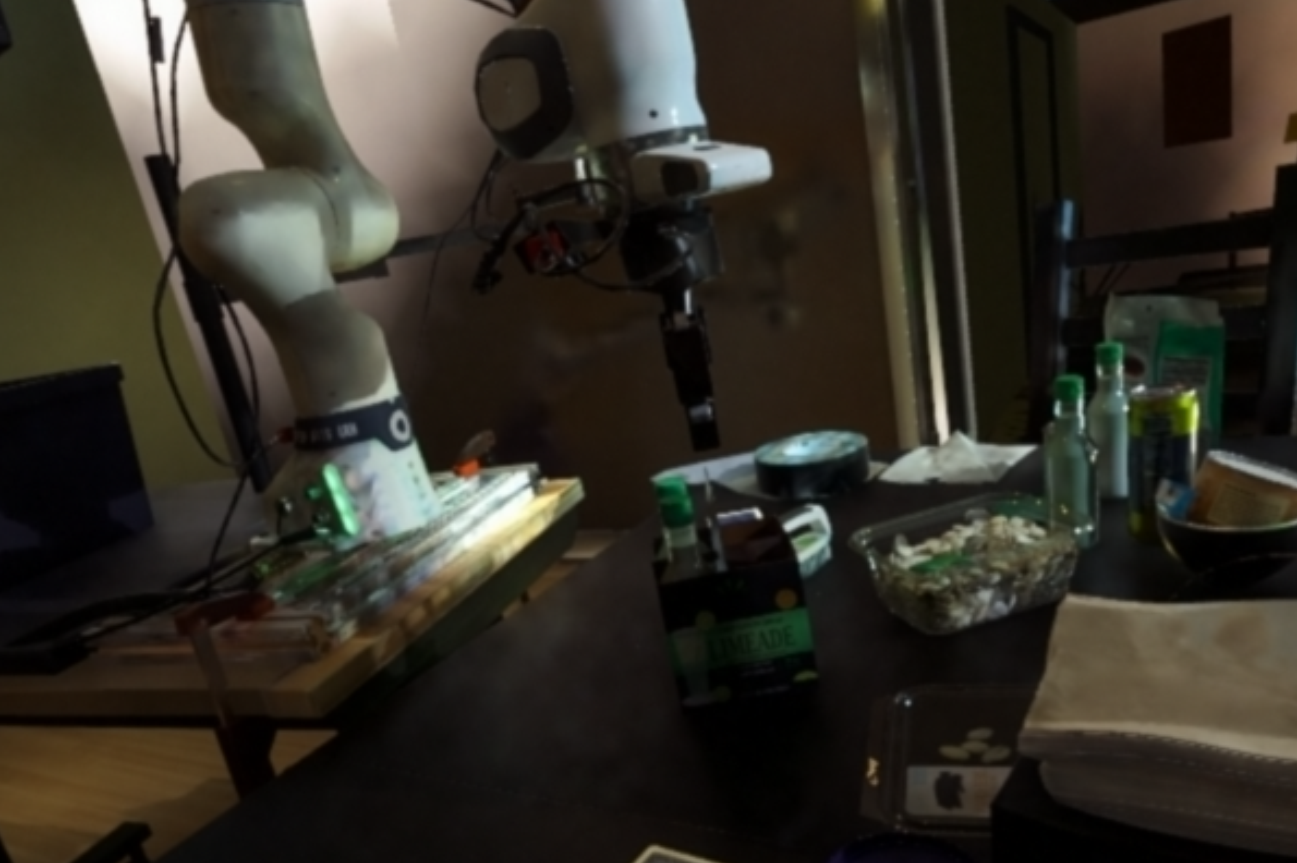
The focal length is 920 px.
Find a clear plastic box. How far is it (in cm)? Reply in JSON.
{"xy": [966, 572], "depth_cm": 75.1}
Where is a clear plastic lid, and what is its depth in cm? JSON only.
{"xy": [912, 803], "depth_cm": 56.8}
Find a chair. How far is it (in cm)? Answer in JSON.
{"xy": [1287, 347], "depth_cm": 134.4}
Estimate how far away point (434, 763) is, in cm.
72.4
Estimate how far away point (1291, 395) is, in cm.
134.8
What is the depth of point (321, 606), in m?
0.867
